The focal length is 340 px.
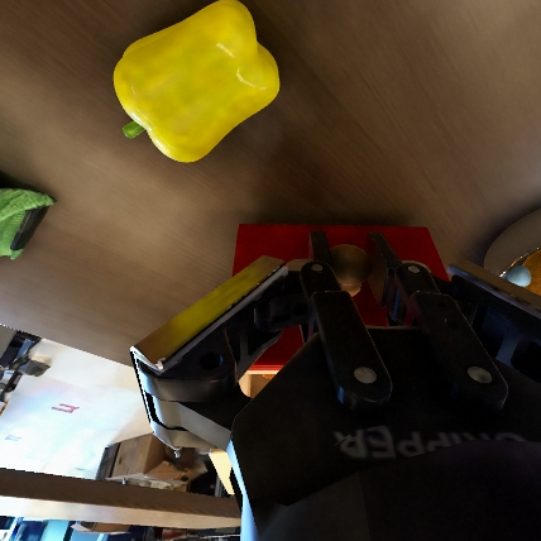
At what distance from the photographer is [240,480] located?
2.59 inches

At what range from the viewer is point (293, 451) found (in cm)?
6.6

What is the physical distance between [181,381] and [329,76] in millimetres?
143

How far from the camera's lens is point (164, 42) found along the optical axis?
4.55 inches

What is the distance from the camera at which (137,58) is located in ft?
0.383

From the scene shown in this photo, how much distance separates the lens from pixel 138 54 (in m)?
0.117

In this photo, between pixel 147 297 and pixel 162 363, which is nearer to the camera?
pixel 162 363

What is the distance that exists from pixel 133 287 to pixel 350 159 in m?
0.194

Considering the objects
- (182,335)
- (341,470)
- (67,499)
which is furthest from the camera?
(67,499)

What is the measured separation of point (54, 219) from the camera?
0.223 metres

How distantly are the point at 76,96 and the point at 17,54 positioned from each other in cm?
2.5

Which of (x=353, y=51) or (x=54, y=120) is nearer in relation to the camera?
(x=353, y=51)

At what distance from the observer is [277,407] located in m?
0.075

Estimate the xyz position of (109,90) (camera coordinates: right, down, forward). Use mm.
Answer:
(-75, -85, 161)

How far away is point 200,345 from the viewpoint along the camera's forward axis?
9.0 centimetres

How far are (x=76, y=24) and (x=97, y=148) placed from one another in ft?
0.188

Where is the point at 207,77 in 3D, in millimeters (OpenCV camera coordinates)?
(-22, -68, 118)

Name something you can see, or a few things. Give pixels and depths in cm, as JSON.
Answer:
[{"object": "yellow bell pepper", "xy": [214, 46], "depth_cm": 11.2}]
